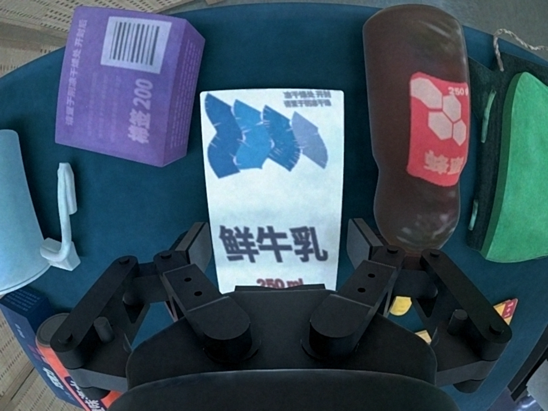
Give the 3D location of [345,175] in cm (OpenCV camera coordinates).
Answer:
(4.3, -1.8, 15.9)

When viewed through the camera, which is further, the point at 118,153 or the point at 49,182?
the point at 49,182

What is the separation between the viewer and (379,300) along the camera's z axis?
72 mm

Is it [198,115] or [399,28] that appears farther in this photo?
[198,115]

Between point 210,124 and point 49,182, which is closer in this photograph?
point 210,124

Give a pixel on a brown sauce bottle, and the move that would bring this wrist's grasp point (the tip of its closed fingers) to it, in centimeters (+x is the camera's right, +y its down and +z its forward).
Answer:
(429, 104), offset (6.3, -5.9, -6.0)

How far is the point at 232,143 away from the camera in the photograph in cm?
11.9

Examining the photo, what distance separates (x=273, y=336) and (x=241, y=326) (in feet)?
0.040

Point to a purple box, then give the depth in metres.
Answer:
(157, 66), 0.105 metres

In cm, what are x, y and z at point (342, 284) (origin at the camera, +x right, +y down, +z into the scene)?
(4.9, 5.7, 18.4)

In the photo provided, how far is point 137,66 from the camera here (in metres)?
0.104

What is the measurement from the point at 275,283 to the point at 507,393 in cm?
74.1

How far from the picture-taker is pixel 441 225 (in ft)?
0.372

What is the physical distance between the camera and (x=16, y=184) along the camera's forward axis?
0.130 meters

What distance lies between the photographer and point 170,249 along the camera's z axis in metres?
0.124

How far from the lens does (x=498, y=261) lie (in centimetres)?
16.0

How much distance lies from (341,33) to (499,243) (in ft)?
0.606

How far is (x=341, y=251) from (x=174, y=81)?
0.466 ft

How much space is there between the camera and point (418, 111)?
9.8cm
